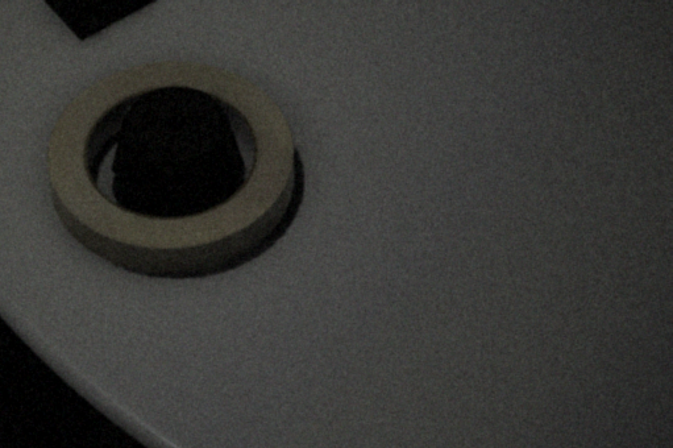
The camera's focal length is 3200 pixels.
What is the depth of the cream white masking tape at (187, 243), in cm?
145.7
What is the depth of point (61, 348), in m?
1.420
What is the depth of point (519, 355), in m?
1.412
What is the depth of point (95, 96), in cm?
148.9
